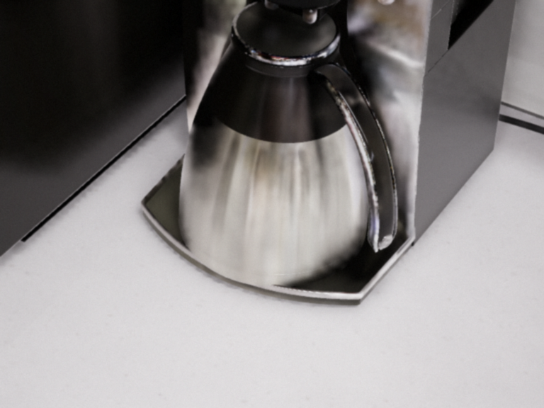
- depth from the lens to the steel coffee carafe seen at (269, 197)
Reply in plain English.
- 1.56m from the camera.
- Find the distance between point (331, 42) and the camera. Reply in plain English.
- The depth is 1.53m.
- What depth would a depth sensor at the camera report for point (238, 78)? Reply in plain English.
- Roughly 1.54m.
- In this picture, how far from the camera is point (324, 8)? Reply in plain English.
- The camera is 1.54m from point (324, 8).
